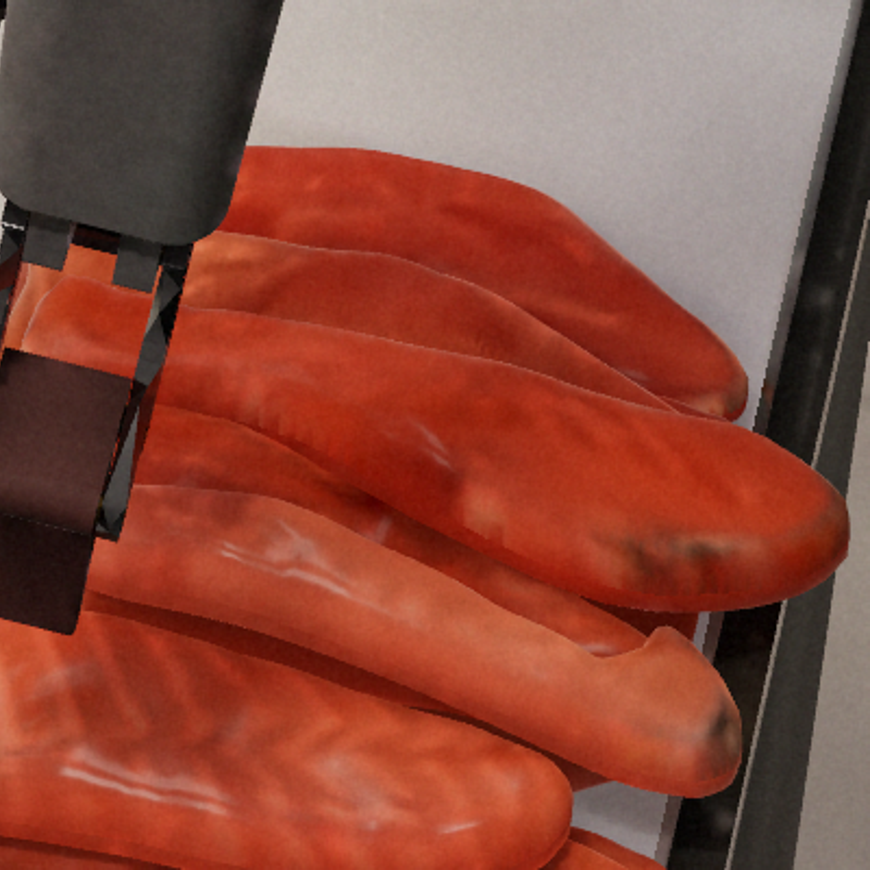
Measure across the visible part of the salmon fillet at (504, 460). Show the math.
Real span ~ 3.9 cm
Edge pixels: (480, 552), (529, 369)
Span in pixels = sqrt((529 - 480)**2 + (552 - 369)**2) = 189 px
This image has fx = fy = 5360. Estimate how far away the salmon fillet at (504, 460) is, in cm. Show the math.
Depth = focal length * real span / span in pixels = 5360 * 3.9 / 189 = 110.6 cm
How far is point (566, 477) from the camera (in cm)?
103.5
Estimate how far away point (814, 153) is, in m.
1.152
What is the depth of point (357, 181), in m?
1.123
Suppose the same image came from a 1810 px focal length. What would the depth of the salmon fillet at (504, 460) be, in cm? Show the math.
Depth = focal length * real span / span in pixels = 1810 * 3.9 / 189 = 37.3 cm
